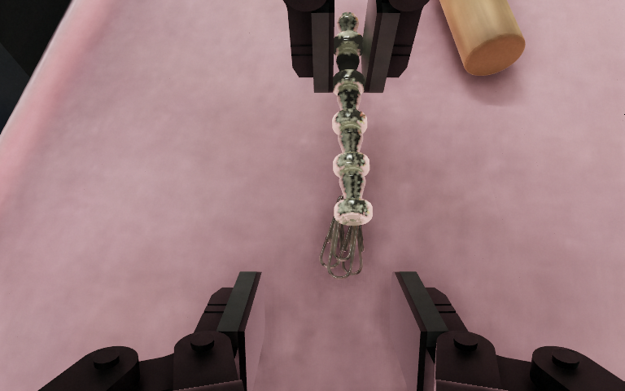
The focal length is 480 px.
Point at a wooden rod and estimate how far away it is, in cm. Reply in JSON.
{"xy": [485, 25], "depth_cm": 19.4}
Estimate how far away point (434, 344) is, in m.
0.11
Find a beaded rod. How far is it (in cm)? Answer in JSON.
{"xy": [347, 47], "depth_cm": 16.8}
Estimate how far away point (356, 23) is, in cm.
17.3
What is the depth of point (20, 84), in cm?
38.4
